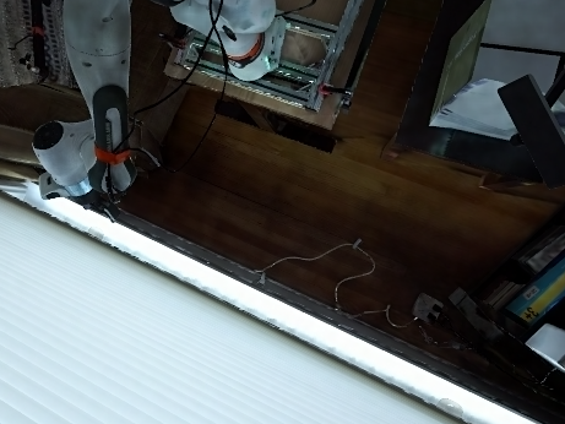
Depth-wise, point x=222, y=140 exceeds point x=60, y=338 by 1.51 meters.
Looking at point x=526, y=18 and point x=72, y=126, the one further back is point x=526, y=18.
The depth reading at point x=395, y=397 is 0.91 meters.
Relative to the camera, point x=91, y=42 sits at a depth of 0.58 meters.
